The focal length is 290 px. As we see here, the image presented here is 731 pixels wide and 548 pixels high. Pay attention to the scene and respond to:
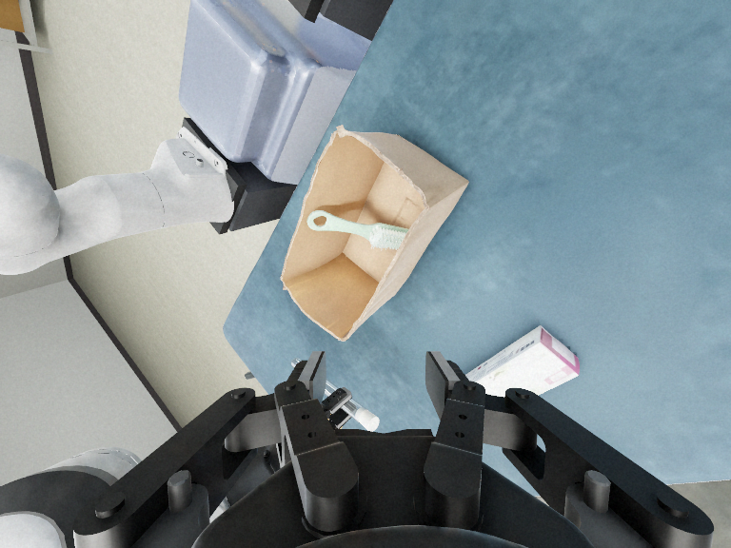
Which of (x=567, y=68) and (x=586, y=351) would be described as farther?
(x=586, y=351)

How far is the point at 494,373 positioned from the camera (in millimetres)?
424

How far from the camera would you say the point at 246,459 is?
0.106 m

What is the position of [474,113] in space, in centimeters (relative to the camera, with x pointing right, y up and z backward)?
(13.5, 19.8, -35.9)

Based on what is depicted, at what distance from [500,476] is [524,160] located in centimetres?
36.7

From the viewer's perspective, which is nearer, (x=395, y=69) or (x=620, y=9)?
(x=620, y=9)

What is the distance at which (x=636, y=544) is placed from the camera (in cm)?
6.4

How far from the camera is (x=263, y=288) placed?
74.6cm

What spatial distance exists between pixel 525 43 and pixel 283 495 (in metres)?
0.430

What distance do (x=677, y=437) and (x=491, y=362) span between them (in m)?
0.225

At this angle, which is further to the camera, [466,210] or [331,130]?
[331,130]

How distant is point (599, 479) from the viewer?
7.2 cm

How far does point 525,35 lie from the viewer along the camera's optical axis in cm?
30.9

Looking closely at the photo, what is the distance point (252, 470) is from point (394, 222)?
372 mm

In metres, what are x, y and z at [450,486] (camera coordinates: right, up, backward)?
(0.018, -0.045, -0.061)

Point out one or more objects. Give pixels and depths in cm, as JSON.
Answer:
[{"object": "light green brush", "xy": [387, 238], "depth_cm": 42.4}, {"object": "cardboard box", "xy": [394, 176], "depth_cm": 43.7}]

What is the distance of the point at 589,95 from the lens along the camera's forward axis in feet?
0.980

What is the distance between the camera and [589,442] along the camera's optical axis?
0.085m
